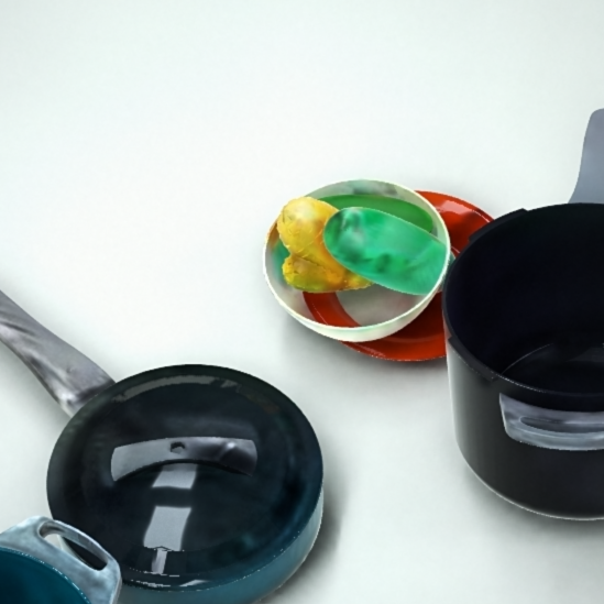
(1) Can you tell how far the toy cookware at (190, 513) is from the camera?
A: 4192 mm
B: 2101 mm
C: 1053 mm
D: 528 mm
Solution: C
(2) Estimate the distance from the camera to the small toy frying pan at (73, 382).
A: 592 mm
B: 1116 mm
Solution: B
(3) Estimate, in the real 3D scene, the distance from the small toy frying pan at (73, 382) to point (130, 470).
A: 27 mm
B: 69 mm
C: 108 mm
D: 43 mm
Solution: B
